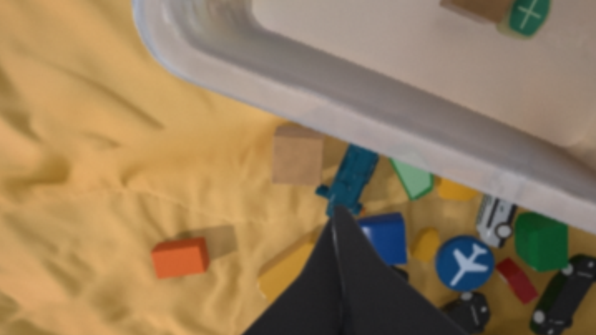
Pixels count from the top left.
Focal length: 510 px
I'd like the distance from the camera to the orange toy brick at (x=196, y=249). No need to be exact. -> approx. 33cm
The small red block at (x=518, y=277) — depth? No need to be exact. -> approx. 33cm
camera to the small yellow toy brick at (x=425, y=241) distance pls
No need to be exact. -> approx. 33cm
I'm wondering how far the brown wooden cube at (x=294, y=146) is from the green toy brick at (x=532, y=228). No need to be exact. -> approx. 16cm
Report the depth value at point (x=540, y=234). No need to be exact. -> approx. 31cm
i need the depth for the green toy brick at (x=532, y=228)
No need to be exact. -> approx. 31cm
